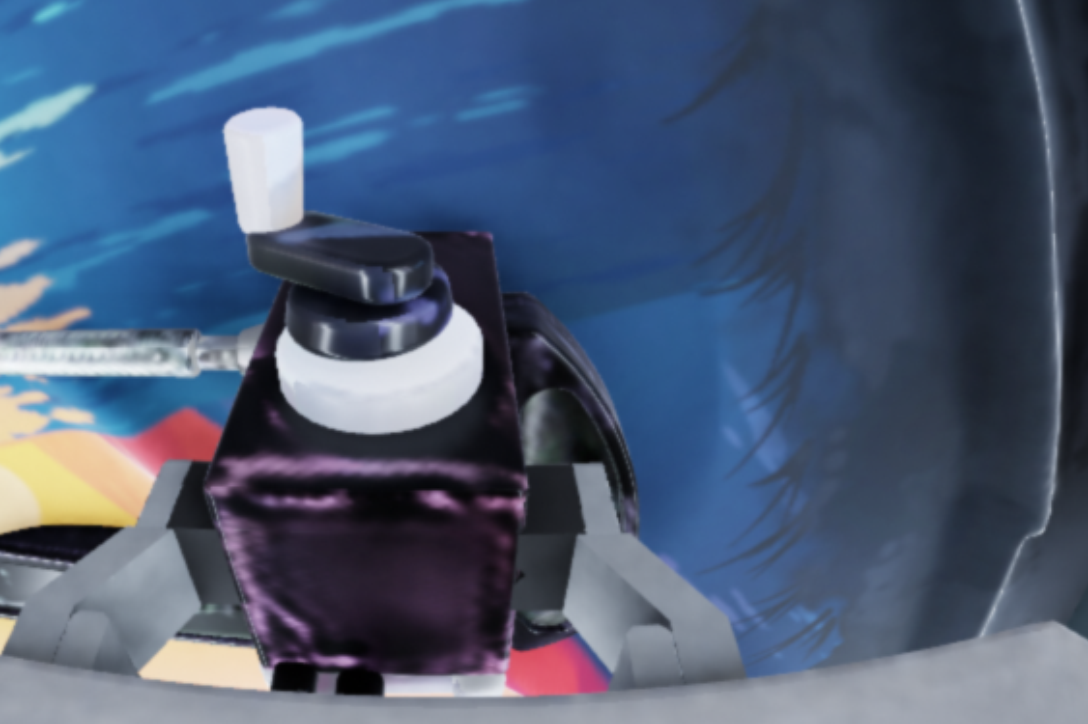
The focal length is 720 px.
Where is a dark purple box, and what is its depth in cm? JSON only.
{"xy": [389, 524], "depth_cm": 9.5}
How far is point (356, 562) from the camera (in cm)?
9.9
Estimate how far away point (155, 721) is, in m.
0.061
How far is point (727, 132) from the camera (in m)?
0.148
